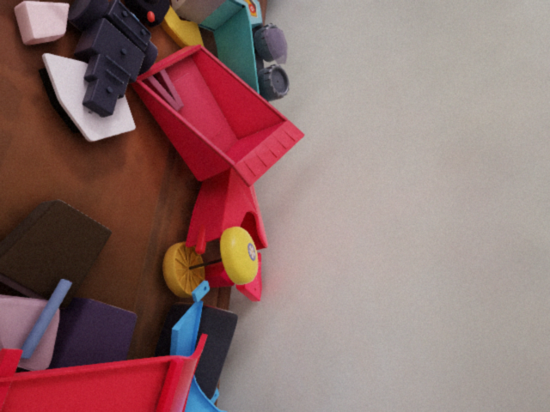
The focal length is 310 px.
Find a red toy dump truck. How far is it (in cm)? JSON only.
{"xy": [192, 140], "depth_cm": 36.5}
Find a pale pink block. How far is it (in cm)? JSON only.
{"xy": [52, 20], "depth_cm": 27.5}
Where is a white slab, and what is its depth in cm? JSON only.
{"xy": [64, 70], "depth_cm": 27.7}
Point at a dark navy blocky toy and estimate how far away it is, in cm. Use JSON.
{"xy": [108, 69], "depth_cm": 29.8}
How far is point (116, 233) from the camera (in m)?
0.339
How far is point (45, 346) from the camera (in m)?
0.232
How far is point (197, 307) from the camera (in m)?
0.344
